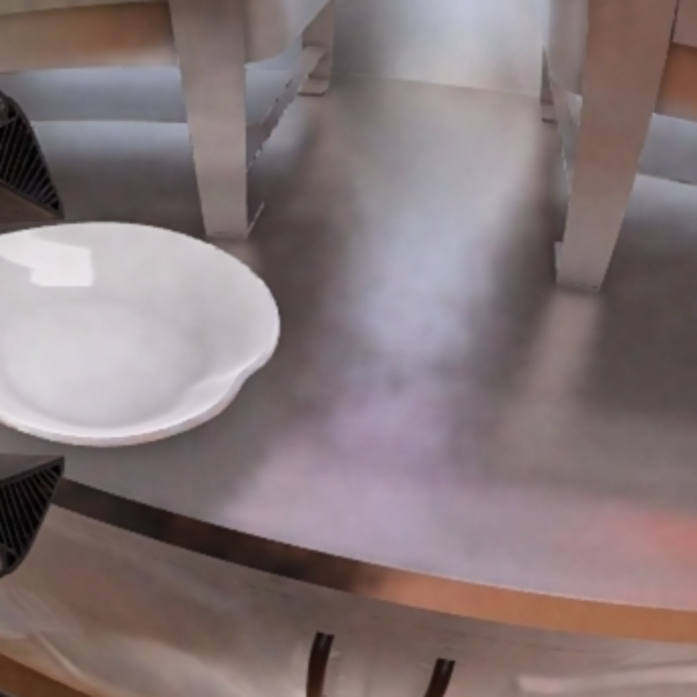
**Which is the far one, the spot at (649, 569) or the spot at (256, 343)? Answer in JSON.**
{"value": "spot at (256, 343)"}

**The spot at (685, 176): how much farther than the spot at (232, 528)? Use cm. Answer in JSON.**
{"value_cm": 14.5}

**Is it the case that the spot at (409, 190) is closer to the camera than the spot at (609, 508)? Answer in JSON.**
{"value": false}

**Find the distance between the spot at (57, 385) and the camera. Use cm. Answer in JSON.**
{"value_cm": 27.8}

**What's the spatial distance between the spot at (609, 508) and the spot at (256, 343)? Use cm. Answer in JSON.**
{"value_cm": 16.5}

